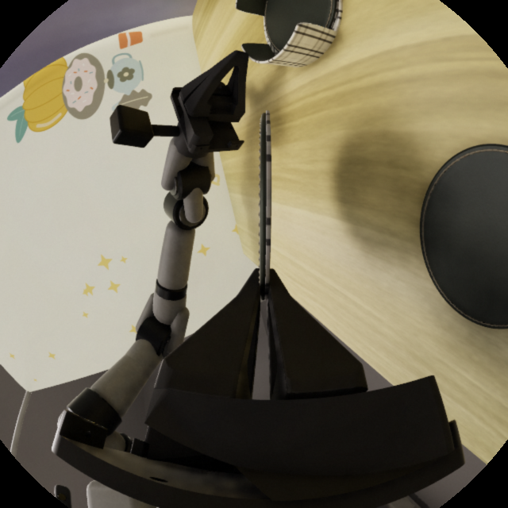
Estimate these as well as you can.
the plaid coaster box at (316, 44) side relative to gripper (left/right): right
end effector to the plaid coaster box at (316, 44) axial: 89 mm
